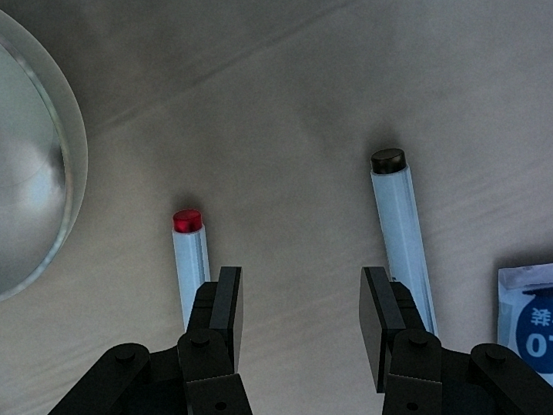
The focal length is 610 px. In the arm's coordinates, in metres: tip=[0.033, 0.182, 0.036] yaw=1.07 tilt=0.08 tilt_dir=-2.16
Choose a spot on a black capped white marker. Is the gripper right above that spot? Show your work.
Black capped white marker: pixel (400, 186)
Going straight down, the gripper lands at: (308, 218)
Error right in the picture: about 0.035 m
Error up in the picture: about 0.021 m
Picture right, in the arm's axes = (cos(yaw), sin(yaw)) = (cos(1.07), sin(1.07)) = (0.480, 0.877)
Picture up, in the arm's axes = (-sin(yaw), cos(yaw)) = (-0.877, 0.480)
Move = error right * picture right + error up * picture up = 0.035 * (0.480, 0.877) + 0.021 * (-0.877, 0.480) = (-0.002, 0.041) m
Goal = tip + move = (0.033, 0.182) + (-0.002, 0.041) = (0.031, 0.223) m
Distance to move = sqrt((-0.002)^2 + 0.041^2) = 0.041 m
Lined up (within 0.02 m)? 0.041 >= 0.02, so no
